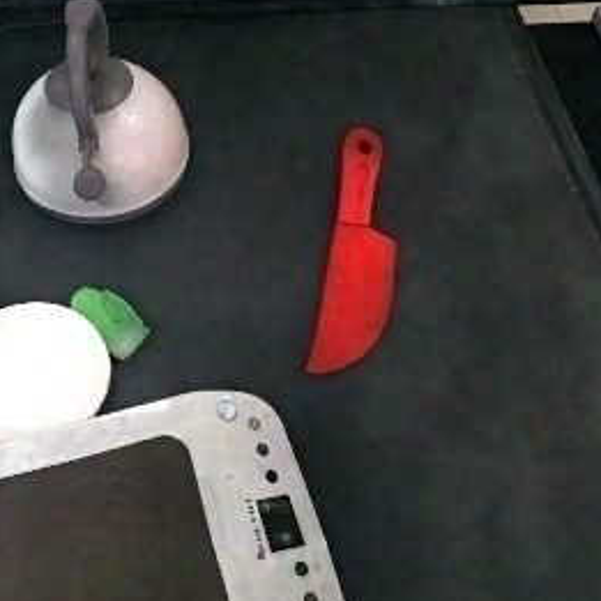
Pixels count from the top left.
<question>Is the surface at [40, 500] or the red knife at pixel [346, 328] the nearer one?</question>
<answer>The surface at [40, 500]</answer>
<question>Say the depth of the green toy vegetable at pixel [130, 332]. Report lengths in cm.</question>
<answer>42.9cm</answer>
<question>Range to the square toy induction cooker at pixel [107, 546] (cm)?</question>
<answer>33.6cm</answer>
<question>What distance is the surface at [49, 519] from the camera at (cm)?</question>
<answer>34.0cm</answer>
